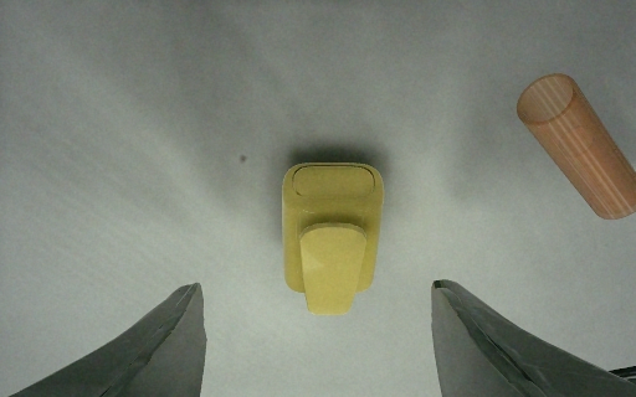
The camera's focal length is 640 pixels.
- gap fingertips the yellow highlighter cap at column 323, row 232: 1 cm
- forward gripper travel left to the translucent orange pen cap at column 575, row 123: 1 cm
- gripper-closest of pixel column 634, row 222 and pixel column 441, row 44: pixel column 441, row 44
